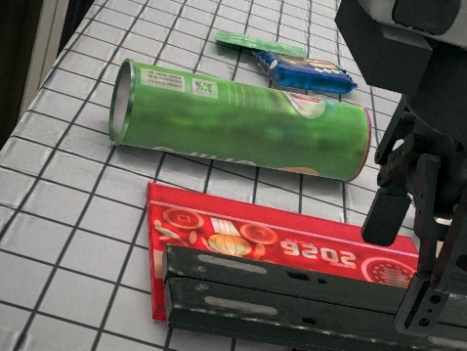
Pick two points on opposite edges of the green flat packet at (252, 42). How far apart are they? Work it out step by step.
Actual span ~ 9.7 cm
Edges: (216, 34), (304, 54)
Span in pixels = sqrt((304 - 216)**2 + (54 - 34)**2) = 90 px
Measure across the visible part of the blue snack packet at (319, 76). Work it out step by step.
Actual span ~ 9.8 cm
Edges: (260, 66), (353, 82)
Span in pixels = sqrt((353 - 260)**2 + (82 - 66)**2) = 94 px
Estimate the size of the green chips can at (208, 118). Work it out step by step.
Actual span ~ 20.9 cm
Edges: (111, 99), (369, 151)
Span in pixels = sqrt((369 - 111)**2 + (151 - 99)**2) = 263 px
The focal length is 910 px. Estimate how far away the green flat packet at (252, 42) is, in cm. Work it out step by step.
Depth = focal length * actual span / span in pixels = 910 * 9.7 / 90 = 98.1 cm
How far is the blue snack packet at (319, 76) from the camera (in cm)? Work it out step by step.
Depth = focal length * actual span / span in pixels = 910 * 9.8 / 94 = 94.9 cm
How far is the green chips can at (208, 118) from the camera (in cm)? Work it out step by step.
Depth = focal length * actual span / span in pixels = 910 * 20.9 / 263 = 72.3 cm
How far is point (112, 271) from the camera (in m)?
0.562
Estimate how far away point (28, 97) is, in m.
1.597
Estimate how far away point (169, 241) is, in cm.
59.2
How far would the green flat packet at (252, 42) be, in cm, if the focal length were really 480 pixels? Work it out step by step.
Depth = focal length * actual span / span in pixels = 480 * 9.7 / 90 = 51.7 cm
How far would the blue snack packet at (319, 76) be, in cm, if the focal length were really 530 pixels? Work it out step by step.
Depth = focal length * actual span / span in pixels = 530 * 9.8 / 94 = 55.3 cm
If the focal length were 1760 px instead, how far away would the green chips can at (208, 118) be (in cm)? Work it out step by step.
Depth = focal length * actual span / span in pixels = 1760 * 20.9 / 263 = 139.9 cm
